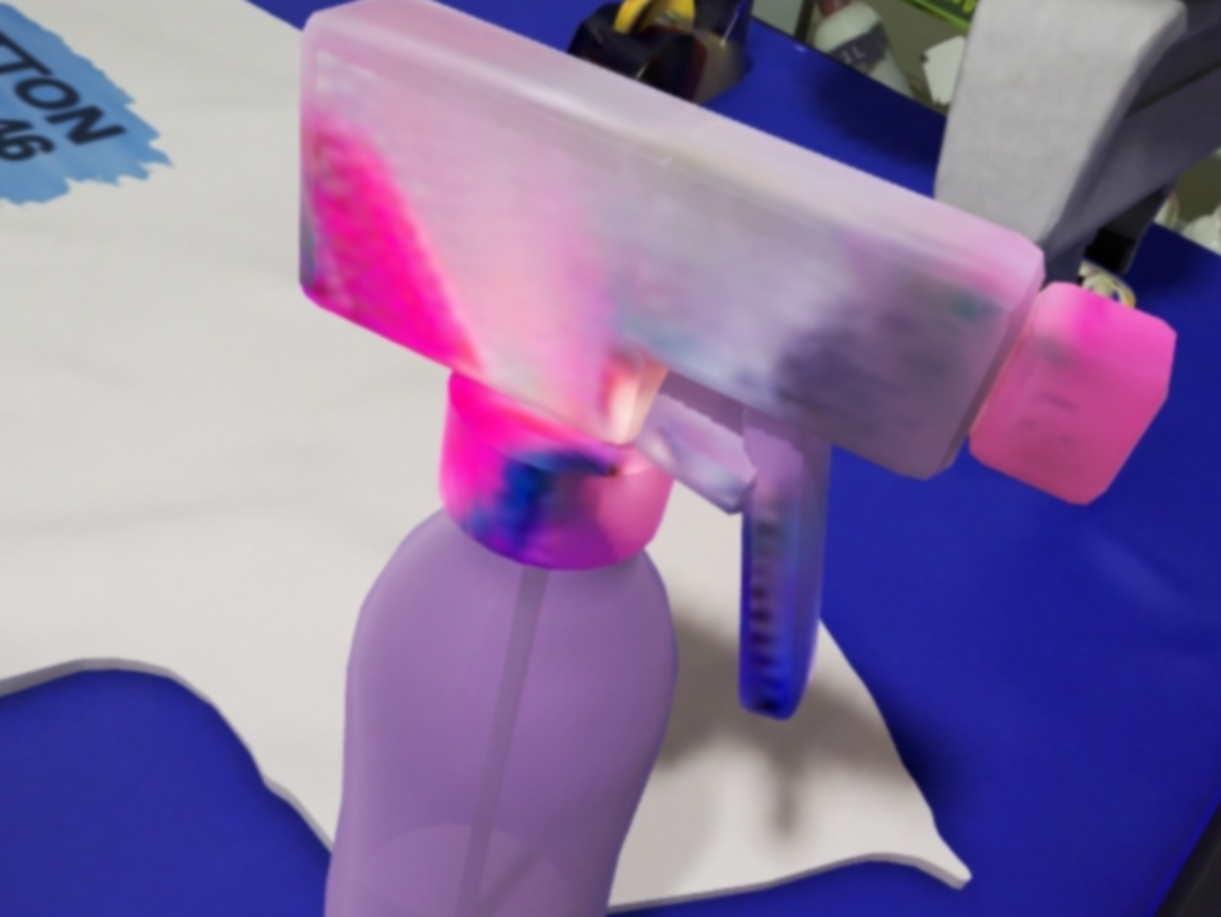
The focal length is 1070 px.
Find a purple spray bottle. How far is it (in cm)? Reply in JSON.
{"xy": [483, 689], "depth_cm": 13.9}
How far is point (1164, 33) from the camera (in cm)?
26.6
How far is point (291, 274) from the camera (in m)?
0.37
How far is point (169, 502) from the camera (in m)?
0.29
